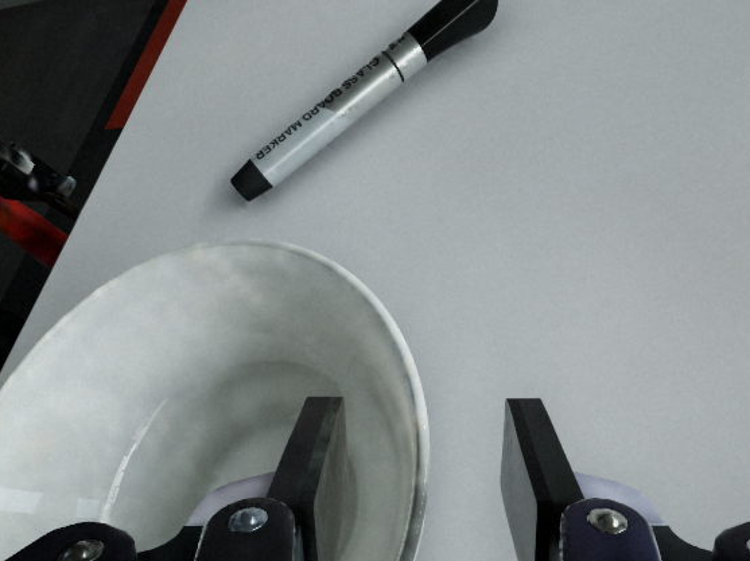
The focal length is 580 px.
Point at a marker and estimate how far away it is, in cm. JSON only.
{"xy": [282, 160], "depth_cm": 24.2}
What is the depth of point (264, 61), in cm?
29.6
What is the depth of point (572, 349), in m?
0.183
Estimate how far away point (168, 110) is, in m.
0.302
